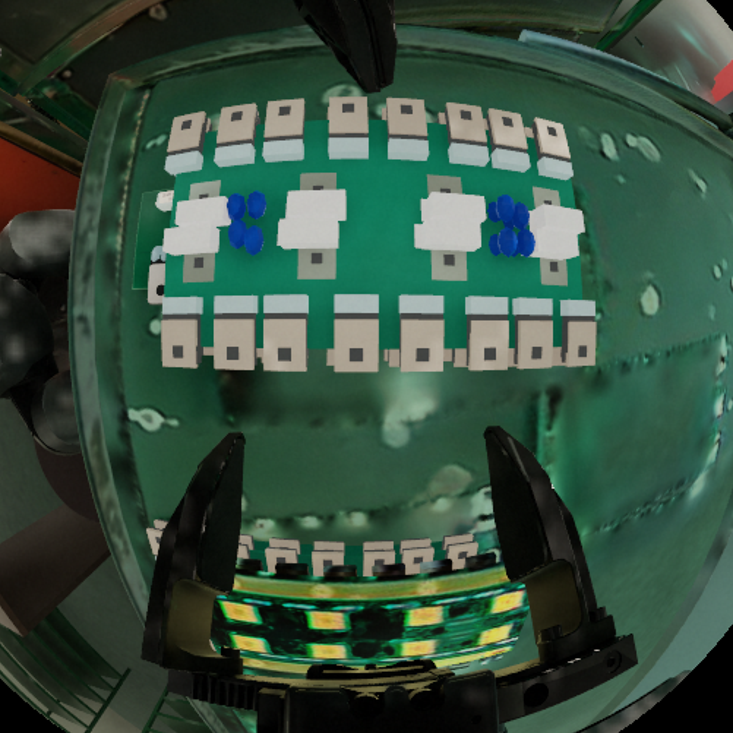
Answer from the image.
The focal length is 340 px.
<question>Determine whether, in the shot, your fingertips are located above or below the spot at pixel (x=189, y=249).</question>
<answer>Below.</answer>
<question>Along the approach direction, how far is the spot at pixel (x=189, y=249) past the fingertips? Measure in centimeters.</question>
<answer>4.0cm.</answer>
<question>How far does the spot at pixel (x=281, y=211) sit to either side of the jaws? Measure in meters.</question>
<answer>0.031m left.</answer>
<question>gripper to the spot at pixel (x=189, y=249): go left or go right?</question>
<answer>Left.</answer>
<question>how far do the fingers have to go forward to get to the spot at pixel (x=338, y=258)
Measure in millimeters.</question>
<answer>43mm.</answer>
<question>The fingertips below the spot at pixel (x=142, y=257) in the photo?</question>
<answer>Yes.</answer>
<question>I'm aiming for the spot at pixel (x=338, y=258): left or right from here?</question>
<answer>Left.</answer>
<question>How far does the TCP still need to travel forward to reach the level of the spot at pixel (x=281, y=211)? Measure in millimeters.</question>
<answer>55mm.</answer>
